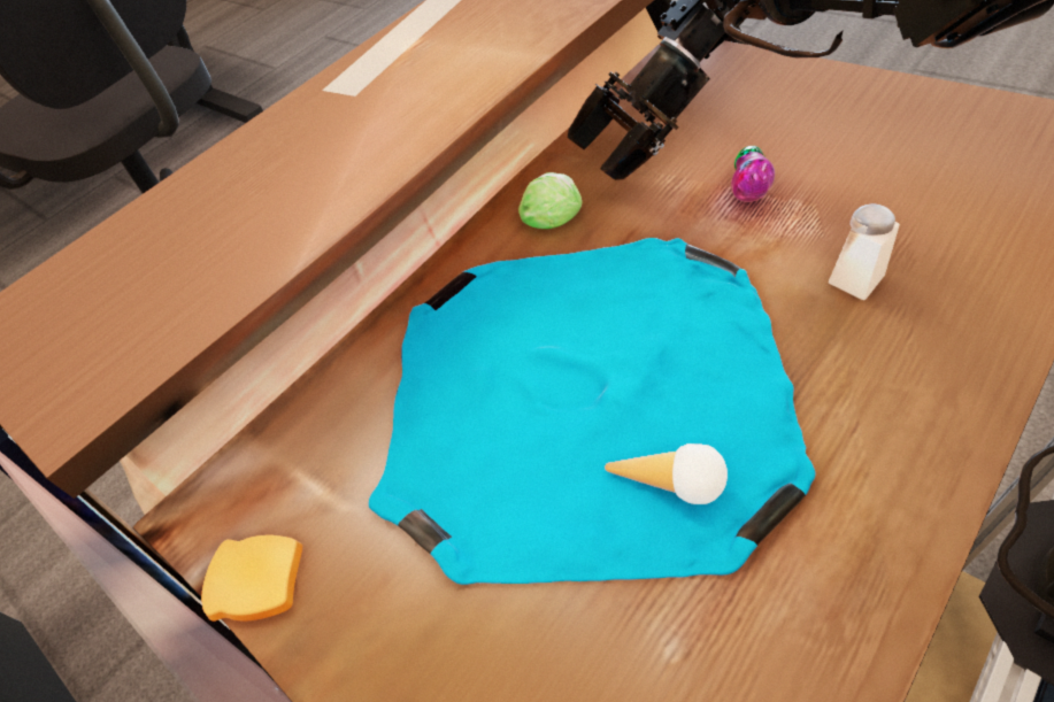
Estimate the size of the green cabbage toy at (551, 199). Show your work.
Actual size ≈ 5.9 cm
Edges: (520, 215), (576, 187)
Size in pixels = sqrt((576 - 520)^2 + (215 - 187)^2) = 63 px
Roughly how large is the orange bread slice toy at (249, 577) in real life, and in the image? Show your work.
Actual size ≈ 6.3 cm
Edges: (204, 577), (295, 577)
Size in pixels = 295 - 204 = 91 px
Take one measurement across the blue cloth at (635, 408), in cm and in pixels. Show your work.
Actual size ≈ 29.2 cm
Edges: (393, 420), (793, 401)
Size in pixels = sqrt((793 - 393)^2 + (420 - 401)^2) = 400 px
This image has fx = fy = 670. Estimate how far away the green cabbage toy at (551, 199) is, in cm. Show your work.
Depth = focal length * actual size / size in pixels = 670 * 5.9 / 63 = 62.7 cm
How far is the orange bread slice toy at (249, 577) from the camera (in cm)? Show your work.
Depth = focal length * actual size / size in pixels = 670 * 6.3 / 91 = 46.4 cm
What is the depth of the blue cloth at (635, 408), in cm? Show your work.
Depth = focal length * actual size / size in pixels = 670 * 29.2 / 400 = 48.9 cm
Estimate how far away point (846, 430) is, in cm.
45.7
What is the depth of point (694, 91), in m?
0.576
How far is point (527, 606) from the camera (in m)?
0.422
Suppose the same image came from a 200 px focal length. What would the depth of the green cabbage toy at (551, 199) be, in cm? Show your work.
Depth = focal length * actual size / size in pixels = 200 * 5.9 / 63 = 18.7 cm
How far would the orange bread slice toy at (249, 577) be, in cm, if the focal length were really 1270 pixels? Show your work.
Depth = focal length * actual size / size in pixels = 1270 * 6.3 / 91 = 87.9 cm
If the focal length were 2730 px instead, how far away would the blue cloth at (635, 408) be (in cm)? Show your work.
Depth = focal length * actual size / size in pixels = 2730 * 29.2 / 400 = 199.3 cm
